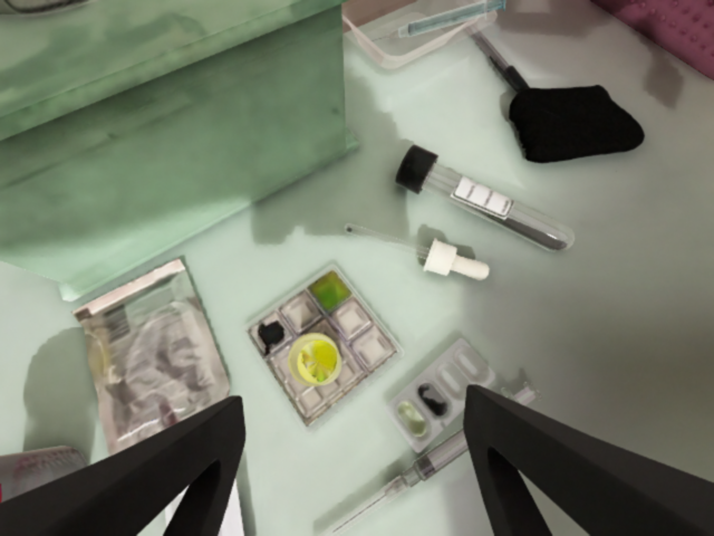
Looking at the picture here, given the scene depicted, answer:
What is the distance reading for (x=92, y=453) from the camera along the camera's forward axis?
176 millimetres

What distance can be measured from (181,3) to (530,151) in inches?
9.57

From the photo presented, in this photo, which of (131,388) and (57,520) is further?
(131,388)

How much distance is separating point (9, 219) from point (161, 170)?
69 millimetres

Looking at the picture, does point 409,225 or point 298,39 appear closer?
point 298,39

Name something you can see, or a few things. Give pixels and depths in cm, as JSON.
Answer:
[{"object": "small blister tray", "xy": [437, 393], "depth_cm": 18.4}, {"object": "black pouch", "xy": [560, 131], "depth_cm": 24.3}, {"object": "clear square palette tray", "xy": [327, 294], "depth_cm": 20.8}, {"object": "test tube", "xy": [441, 181], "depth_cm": 21.8}]

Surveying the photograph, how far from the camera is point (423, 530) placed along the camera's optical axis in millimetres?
164

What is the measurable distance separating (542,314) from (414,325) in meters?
0.088

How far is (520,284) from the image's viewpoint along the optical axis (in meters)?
0.214

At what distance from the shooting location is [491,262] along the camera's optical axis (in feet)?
0.721

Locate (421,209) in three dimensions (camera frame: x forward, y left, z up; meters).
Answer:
(0.236, -0.050, 0.045)

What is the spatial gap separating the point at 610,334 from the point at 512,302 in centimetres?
6.5

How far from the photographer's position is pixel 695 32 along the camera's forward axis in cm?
28.1

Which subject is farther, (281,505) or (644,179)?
(644,179)

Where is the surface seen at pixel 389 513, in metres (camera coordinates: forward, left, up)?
(0.167, -0.018, -0.134)

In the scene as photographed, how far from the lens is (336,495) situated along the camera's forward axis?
169 millimetres

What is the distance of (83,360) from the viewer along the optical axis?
0.640 feet

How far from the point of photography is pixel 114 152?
147mm
